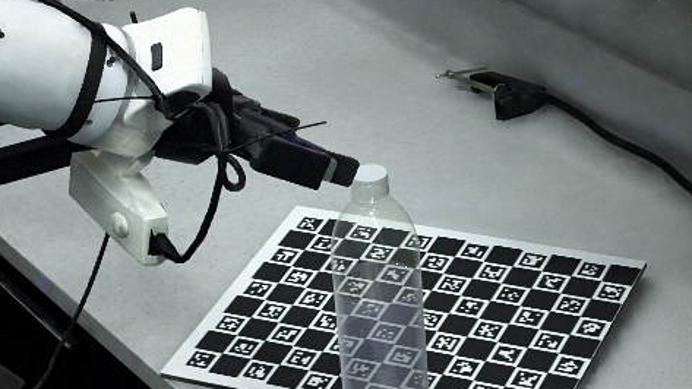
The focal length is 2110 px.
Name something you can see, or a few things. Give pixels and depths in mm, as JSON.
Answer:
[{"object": "water bottle", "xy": [386, 370], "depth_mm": 1717}, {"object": "black flexible strip", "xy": [508, 107], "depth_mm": 2369}]

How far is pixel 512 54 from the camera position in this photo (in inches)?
95.76

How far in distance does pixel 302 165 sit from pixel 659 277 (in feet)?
2.058

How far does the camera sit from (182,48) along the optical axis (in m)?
1.467

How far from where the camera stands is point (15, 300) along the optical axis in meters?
2.327

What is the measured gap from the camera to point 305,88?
2.490m

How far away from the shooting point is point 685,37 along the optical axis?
2179 millimetres

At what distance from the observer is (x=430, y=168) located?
7.515 feet

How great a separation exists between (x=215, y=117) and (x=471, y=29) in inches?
43.56

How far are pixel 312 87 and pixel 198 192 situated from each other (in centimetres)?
27.2

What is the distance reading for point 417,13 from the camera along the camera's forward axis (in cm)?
257.8

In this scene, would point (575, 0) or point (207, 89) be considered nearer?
point (207, 89)

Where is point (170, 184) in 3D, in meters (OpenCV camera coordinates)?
(-0.191, -0.010, 2.302)

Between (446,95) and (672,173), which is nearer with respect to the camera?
(672,173)

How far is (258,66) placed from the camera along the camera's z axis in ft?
8.377

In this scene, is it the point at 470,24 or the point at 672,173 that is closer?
the point at 672,173

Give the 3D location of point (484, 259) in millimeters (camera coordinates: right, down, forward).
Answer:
(136, 64, 2068)

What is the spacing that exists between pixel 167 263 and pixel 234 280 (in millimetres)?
82
